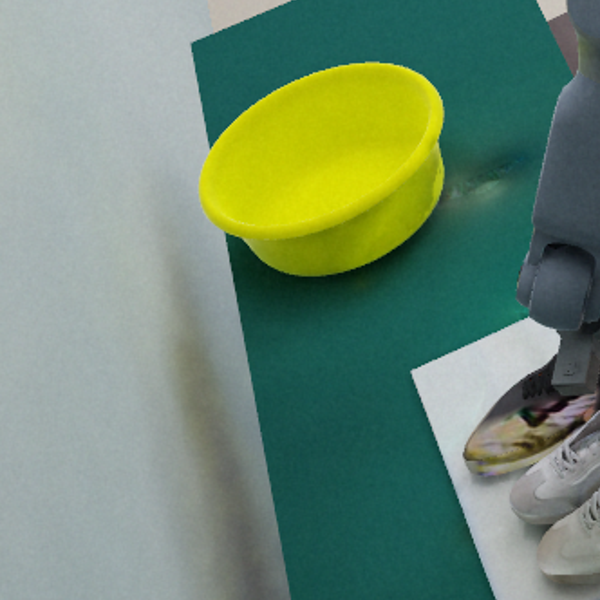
What is the width of the yellow plastic tub at (331,154)?
[1] 0.37 m [2] 0.65 m [3] 1.15 m
Answer: [1]
Guess how far the yellow plastic tub at (331,154) is from the lens.
[1] 2.88 m [2] 1.65 m
Answer: [1]
